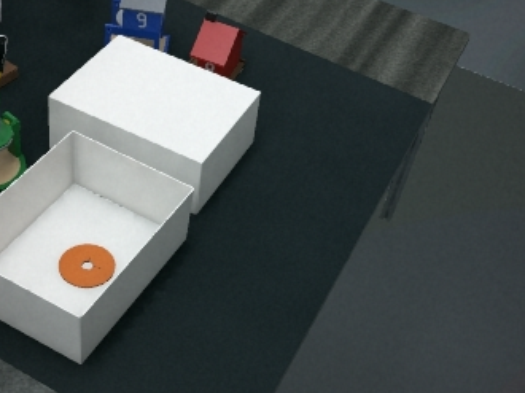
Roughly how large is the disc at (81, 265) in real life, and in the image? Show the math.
Real size ~ 10.9 cm
Endpoints: (59, 265), (116, 265)
Apparent size = 116 - 59 = 57 px
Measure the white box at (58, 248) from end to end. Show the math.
Real size ~ 40.8 cm
Endpoints: (0, 319), (134, 159)
Apparent size = sqrt((134 - 0)**2 + (319 - 159)**2) = 209 px
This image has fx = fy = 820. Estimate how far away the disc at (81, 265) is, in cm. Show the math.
Depth = focal length * real size / apparent size = 820 * 10.9 / 57 = 156.8 cm
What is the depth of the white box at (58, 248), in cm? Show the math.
Depth = focal length * real size / apparent size = 820 * 40.8 / 209 = 160.1 cm
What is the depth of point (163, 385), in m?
1.45
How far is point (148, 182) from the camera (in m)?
1.64
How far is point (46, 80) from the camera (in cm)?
198.6
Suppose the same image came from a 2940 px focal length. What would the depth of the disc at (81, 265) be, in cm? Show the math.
Depth = focal length * real size / apparent size = 2940 * 10.9 / 57 = 562.2 cm
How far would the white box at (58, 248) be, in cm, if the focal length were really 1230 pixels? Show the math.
Depth = focal length * real size / apparent size = 1230 * 40.8 / 209 = 240.1 cm
